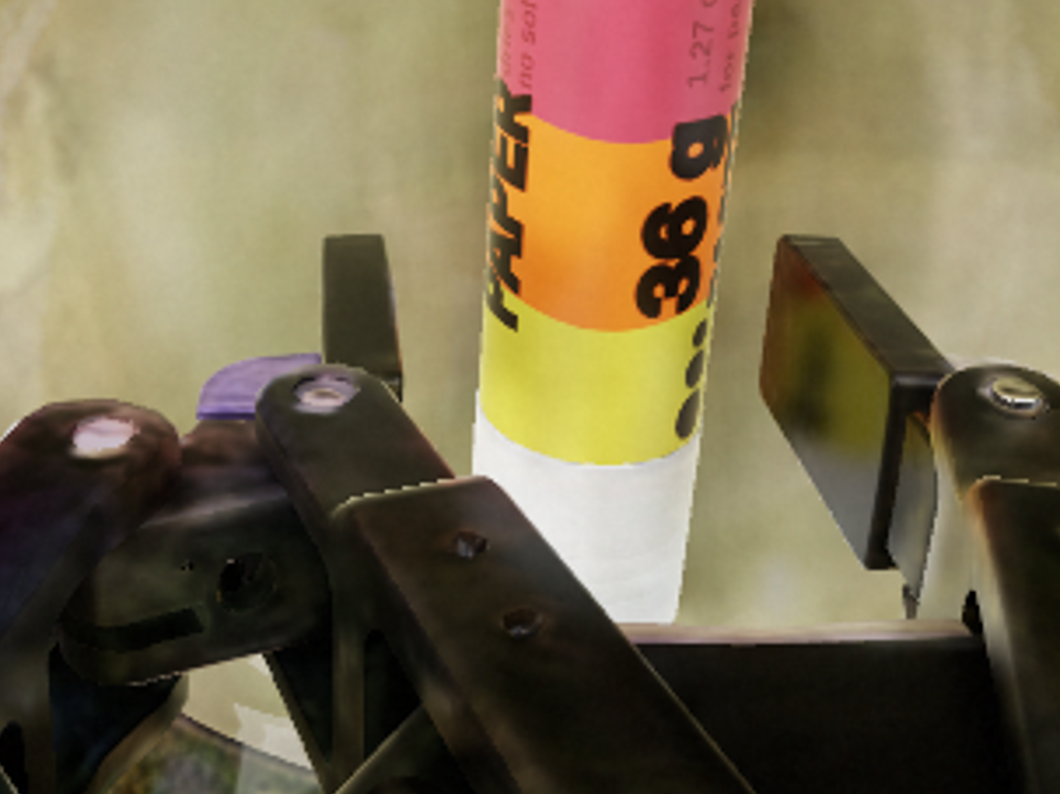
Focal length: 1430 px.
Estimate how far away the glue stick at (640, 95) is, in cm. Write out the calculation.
Physical size ≈ 2.8 cm
Opposite edges: (496, 87), (741, 102)
Size in pixels = √((741 - 496)² + (102 - 87)²) = 245 px
Depth = focal length × physical size / size in pixels = 1430 × 2.8 / 245 = 16.3 cm
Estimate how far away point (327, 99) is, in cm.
19.3
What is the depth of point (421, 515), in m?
0.10
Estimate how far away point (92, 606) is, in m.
0.12
